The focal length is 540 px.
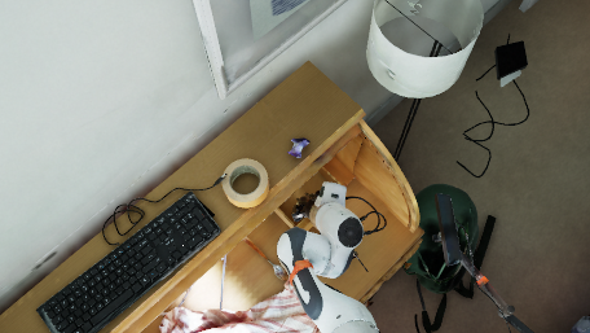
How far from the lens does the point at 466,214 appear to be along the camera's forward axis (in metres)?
2.173

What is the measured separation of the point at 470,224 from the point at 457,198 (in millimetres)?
118

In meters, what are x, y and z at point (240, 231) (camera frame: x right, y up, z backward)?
(-0.144, -0.169, -1.429)

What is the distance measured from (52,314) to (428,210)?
1.445 metres

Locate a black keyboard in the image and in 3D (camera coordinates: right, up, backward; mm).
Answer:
(111, 281), at (-442, -278, -1328)

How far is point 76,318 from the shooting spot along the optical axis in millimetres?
1301

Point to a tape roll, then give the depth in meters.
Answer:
(254, 165), 1.391 meters

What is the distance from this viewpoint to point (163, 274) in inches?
52.60

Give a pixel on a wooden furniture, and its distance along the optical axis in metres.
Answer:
(362, 298), 1.758 metres

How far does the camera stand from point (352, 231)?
1.280 m

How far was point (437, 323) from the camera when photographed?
237.9 centimetres

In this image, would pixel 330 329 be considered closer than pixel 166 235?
Yes

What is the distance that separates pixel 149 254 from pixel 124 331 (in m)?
0.194

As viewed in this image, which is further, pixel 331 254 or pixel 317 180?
pixel 317 180

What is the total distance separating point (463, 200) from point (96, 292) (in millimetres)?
1488

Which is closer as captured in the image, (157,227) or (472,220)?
(157,227)

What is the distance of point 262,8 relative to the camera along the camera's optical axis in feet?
3.979

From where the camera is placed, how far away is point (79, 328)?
1291 millimetres

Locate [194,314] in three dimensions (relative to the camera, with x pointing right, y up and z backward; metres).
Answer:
(-0.309, -0.455, -1.697)

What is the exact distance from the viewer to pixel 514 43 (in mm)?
2839
